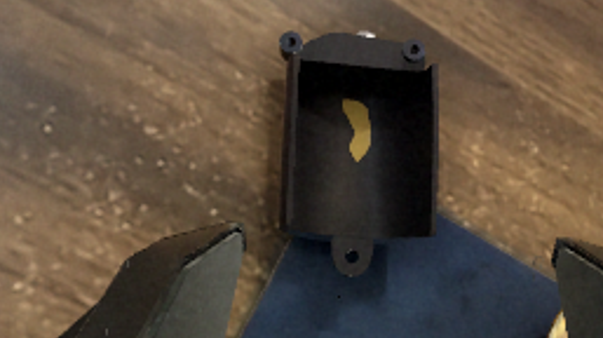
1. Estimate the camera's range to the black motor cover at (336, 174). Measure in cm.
Approx. 15.6 centimeters
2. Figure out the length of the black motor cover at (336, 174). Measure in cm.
Approx. 5.9 centimeters
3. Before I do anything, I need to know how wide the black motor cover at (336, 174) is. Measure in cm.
Approx. 3.7 centimeters
